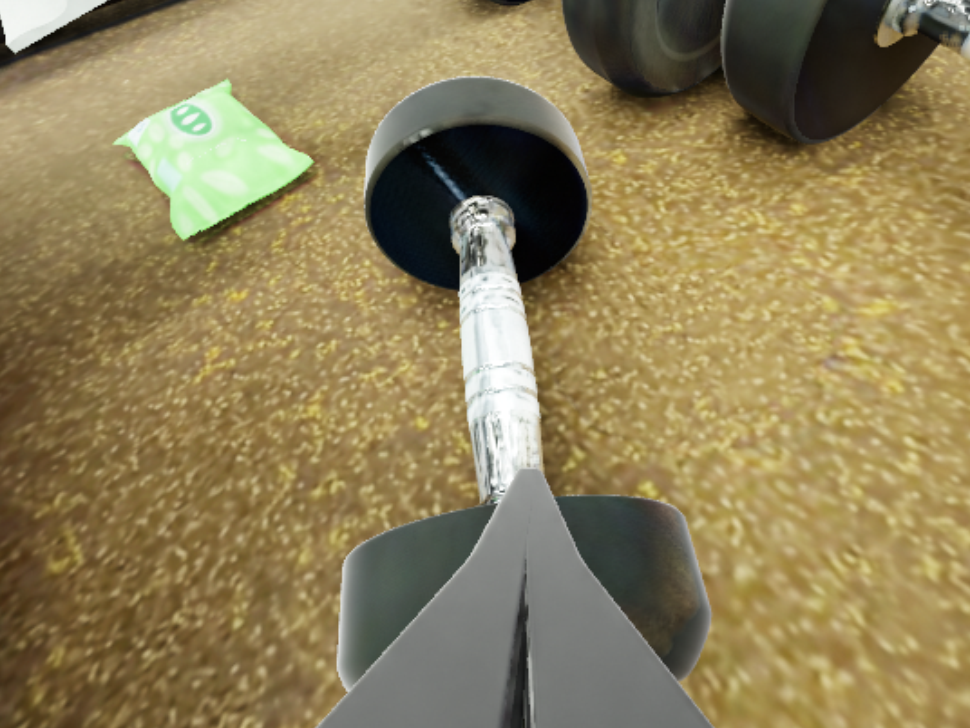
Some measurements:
Q: how far do the fingers have to go forward to get to the small black dumbbell at (x=475, y=200)
Report lengths in m.
A: 0.167 m
Q: How far should I advance the hand so its fingertips are level with the green wet wipe packet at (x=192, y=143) in m?
A: 0.285 m
Q: Would moving the gripper 0.4 m in its pointing direction leave it still before the point at (x=151, y=252)? Return a boolean.
A: False
Q: Relative to my fingertips, how far to the side is the point at (x=565, y=444) in m?
A: Right 0.014 m
Q: Is the green wet wipe packet left or right of the gripper, and by how much in m?
A: Left 0.228 m
Q: From the wrist camera view, is the small black dumbbell at (x=475, y=200) on the gripper's left side? Return a boolean.
A: True
Q: Is the point at (x=218, y=517) less than 0.11 m from the gripper's fingertips? Return a boolean.
A: False
Q: Sideways, where's the point at (x=151, y=252) compared to the fingertips in m?
A: Left 0.252 m
